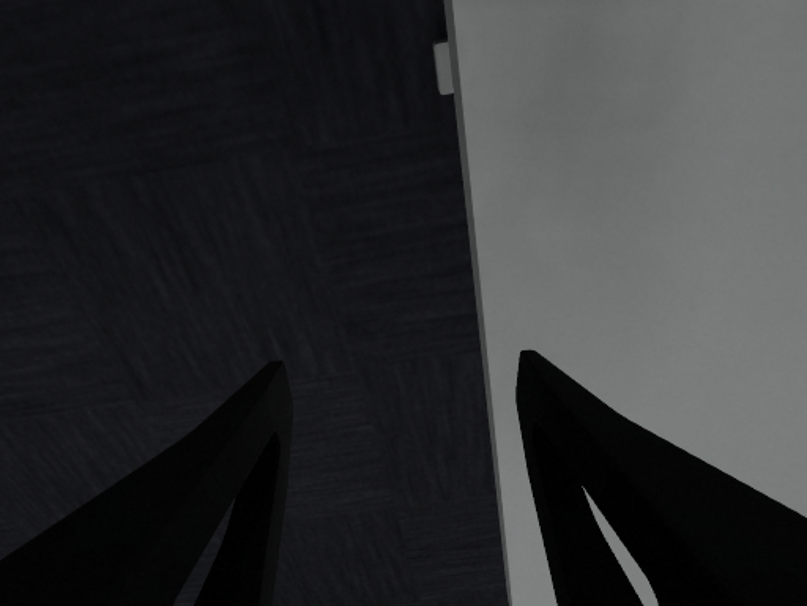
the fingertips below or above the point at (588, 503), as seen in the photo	above
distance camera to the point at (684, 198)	0.192 m
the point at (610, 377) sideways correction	0.093 m to the right
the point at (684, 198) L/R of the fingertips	right
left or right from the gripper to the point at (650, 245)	right
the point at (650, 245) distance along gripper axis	0.087 m
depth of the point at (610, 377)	0.239 m
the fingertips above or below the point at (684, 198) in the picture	below
